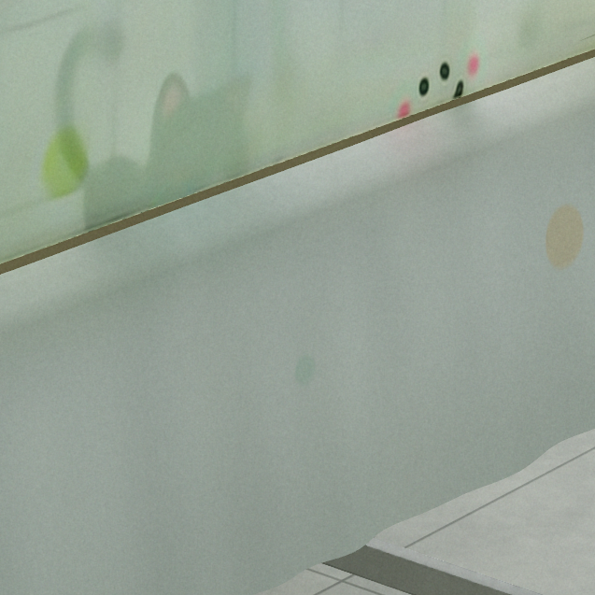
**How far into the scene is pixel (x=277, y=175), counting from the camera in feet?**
7.0ft, roughly.

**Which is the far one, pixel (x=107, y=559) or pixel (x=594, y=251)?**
Pixel (x=594, y=251) is the more distant one.

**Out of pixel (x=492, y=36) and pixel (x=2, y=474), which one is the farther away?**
It's pixel (x=492, y=36).

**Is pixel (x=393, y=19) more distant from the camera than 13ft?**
No

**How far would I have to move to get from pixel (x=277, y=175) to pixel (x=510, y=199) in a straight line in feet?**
About 0.9ft apart.

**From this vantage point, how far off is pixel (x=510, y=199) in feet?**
Somewhere near 7.6ft.

